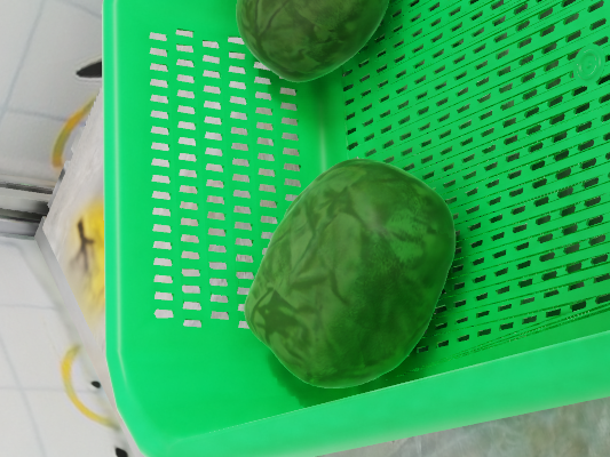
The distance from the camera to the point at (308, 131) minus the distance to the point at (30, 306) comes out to -25.0 cm.
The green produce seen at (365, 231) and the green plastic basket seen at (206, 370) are 9.8 cm apart.
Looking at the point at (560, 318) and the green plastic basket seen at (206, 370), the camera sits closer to the point at (560, 318).
